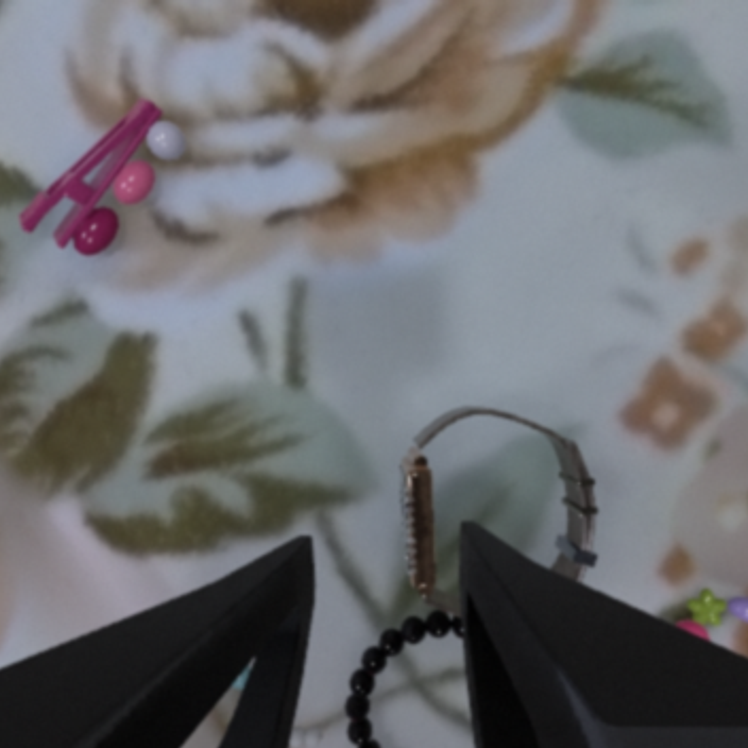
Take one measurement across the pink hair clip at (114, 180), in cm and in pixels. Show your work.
Real size ≈ 4.7 cm
Edges: (53, 237), (176, 125)
Size in the image = sqrt((176 - 53)^2 + (237 - 125)^2) = 166 px
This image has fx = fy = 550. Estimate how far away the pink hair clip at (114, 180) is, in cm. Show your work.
Depth = focal length * real size / size in the image = 550 * 4.7 / 166 = 15.6 cm
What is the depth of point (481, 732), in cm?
8.3
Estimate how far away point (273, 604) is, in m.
0.082
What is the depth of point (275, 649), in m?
0.095
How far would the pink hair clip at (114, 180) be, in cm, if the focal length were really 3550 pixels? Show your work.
Depth = focal length * real size / size in the image = 3550 * 4.7 / 166 = 100.5 cm
